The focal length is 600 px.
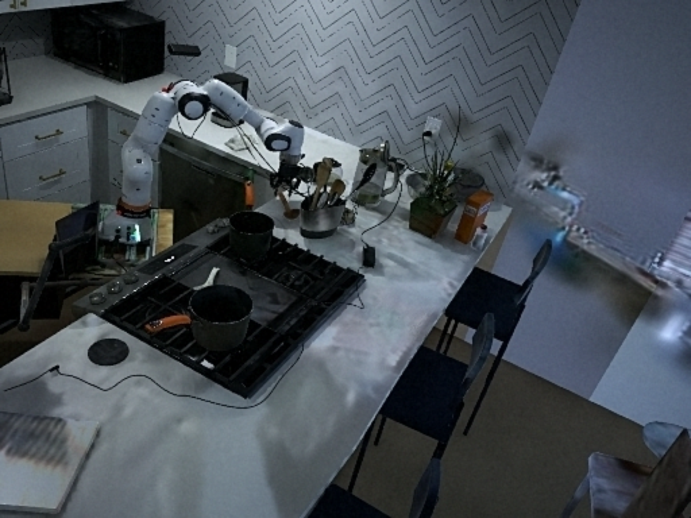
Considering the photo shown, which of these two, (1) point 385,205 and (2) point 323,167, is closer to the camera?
(2) point 323,167

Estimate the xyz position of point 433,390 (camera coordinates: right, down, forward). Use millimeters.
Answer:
(333, 496, 2263)

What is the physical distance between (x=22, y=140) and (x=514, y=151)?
248.4 centimetres

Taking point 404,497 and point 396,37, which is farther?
point 396,37

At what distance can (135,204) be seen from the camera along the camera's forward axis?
7.953 ft

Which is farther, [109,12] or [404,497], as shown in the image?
[109,12]

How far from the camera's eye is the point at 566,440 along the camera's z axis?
309.5 cm

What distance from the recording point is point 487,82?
291.3 centimetres

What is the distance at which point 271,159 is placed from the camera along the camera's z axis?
10.022 ft

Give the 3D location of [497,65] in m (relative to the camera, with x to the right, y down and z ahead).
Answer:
(0.722, -0.921, 2.858)

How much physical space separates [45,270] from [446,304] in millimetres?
1382

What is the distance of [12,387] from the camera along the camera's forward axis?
1605 millimetres

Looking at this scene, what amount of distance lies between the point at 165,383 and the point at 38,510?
0.463 metres

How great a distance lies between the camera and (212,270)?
2.130 meters

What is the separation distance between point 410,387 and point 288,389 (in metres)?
0.628

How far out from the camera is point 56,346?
1.759 metres

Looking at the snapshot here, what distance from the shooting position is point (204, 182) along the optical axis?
10.589 ft
